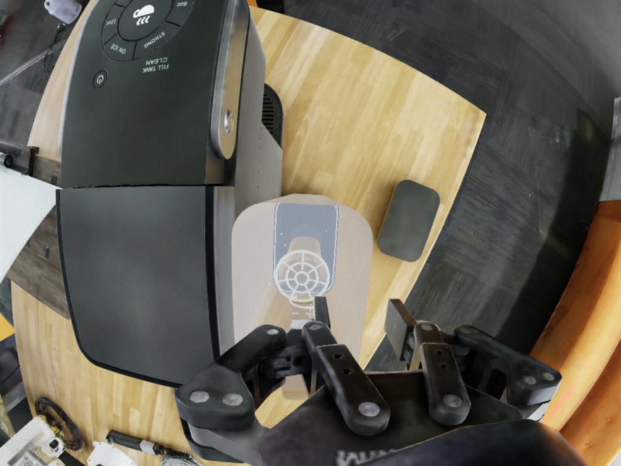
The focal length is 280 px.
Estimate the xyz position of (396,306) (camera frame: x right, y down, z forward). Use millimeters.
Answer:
(48, 41, 152)

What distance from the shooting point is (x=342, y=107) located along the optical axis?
0.42 metres

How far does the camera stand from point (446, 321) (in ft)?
4.14

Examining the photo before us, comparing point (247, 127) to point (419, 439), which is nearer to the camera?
point (419, 439)

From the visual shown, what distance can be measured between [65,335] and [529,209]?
192.1 cm

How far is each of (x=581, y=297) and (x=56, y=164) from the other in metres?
1.85

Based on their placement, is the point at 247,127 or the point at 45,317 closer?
the point at 247,127

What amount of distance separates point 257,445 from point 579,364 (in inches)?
66.66

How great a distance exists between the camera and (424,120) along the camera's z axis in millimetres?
417

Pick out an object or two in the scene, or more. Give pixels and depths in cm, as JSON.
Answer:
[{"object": "water reservoir lid", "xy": [409, 215], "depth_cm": 41.2}]

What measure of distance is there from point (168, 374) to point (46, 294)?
29.2cm

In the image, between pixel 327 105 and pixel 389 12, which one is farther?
pixel 389 12

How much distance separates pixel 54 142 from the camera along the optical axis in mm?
416

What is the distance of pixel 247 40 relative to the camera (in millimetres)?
151

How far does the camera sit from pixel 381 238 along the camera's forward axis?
0.42 m

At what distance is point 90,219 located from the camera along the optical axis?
133 millimetres

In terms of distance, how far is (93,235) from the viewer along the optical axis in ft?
0.44

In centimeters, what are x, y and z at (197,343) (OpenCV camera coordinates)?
(-6.4, 6.2, 14.3)
